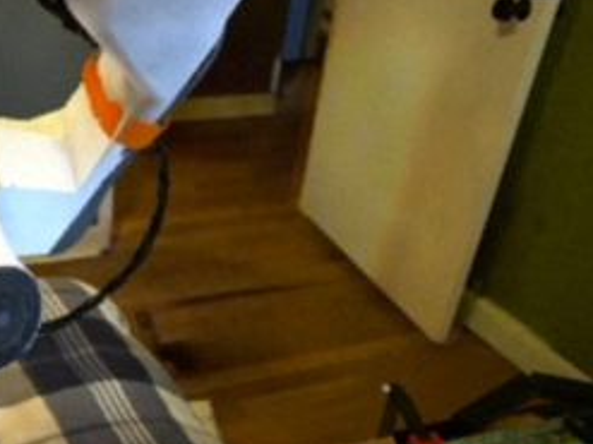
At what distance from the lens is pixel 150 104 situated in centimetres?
51.4

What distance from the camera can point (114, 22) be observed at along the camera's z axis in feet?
1.313

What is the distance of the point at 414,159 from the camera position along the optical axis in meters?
2.435

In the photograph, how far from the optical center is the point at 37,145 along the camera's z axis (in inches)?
21.56

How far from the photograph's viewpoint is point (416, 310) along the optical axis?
243.2cm

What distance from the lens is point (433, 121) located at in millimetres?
2353

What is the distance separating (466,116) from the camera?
7.327 feet

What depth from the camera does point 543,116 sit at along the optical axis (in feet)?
7.447

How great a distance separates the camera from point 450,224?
228.7 centimetres
